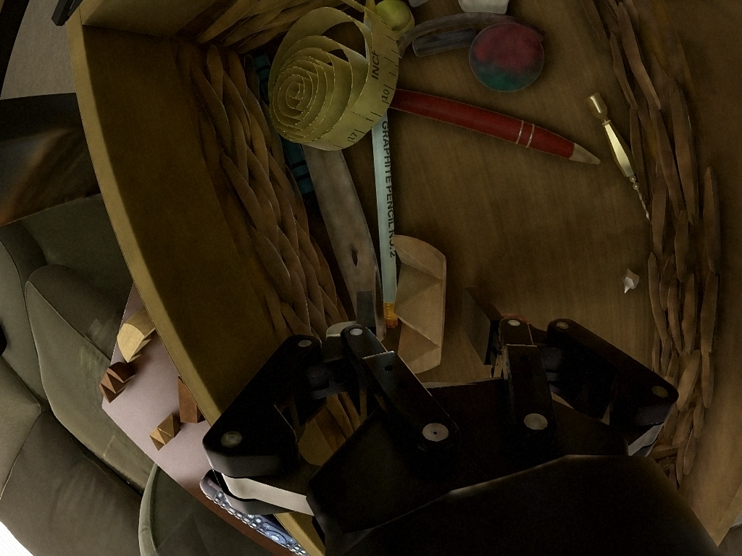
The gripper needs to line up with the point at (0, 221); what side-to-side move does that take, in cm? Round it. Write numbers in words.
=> left by thirty centimetres
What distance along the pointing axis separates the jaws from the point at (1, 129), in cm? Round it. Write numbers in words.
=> two centimetres
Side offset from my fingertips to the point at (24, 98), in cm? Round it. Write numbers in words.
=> left by twenty-eight centimetres
